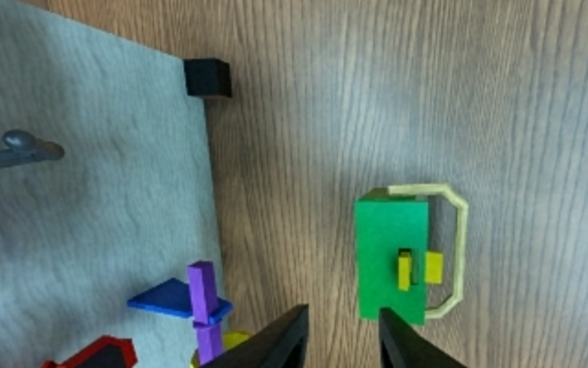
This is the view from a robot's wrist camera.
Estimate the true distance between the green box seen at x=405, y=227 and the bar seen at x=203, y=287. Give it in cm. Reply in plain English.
My estimate is 17.3 centimeters.
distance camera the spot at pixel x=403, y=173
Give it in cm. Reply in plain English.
Approximately 26.3 centimeters.
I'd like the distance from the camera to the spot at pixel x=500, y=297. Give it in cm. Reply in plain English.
About 22.5 centimeters.
